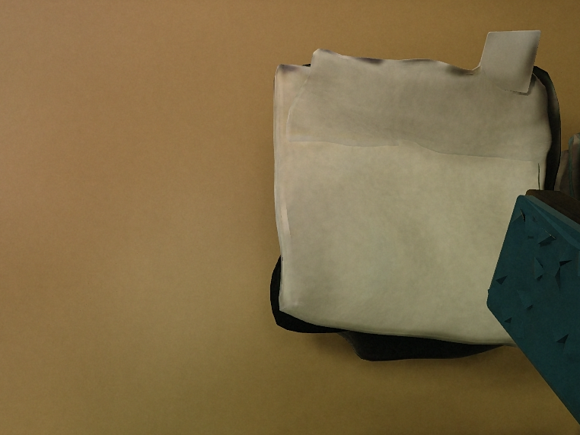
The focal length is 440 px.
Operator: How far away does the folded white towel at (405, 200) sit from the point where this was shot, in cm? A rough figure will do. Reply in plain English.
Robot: Seen from the camera, the folded white towel at (405, 200) lies at a depth of 24 cm.
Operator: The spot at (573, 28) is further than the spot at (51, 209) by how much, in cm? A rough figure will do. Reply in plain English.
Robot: The additional distance from the camera to the spot at (573, 28), beyond the spot at (51, 209), is 14 cm.
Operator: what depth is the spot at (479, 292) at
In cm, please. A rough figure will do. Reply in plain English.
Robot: In camera coordinates, the spot at (479, 292) has a depth of 23 cm.
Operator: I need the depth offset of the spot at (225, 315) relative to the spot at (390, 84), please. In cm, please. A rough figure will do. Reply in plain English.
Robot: In this image, the spot at (225, 315) is behind the spot at (390, 84) by roughly 6 cm.
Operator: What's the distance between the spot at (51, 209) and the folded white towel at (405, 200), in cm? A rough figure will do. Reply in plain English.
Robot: The folded white towel at (405, 200) lies at a distance from the spot at (51, 209) of about 21 cm.
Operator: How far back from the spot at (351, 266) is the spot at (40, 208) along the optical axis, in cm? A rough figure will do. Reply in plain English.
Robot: Along the depth axis, the spot at (40, 208) lies beyond the spot at (351, 266) by 5 cm.
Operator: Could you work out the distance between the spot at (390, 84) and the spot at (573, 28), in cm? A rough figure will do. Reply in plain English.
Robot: The distance from the spot at (390, 84) to the spot at (573, 28) is 31 cm.
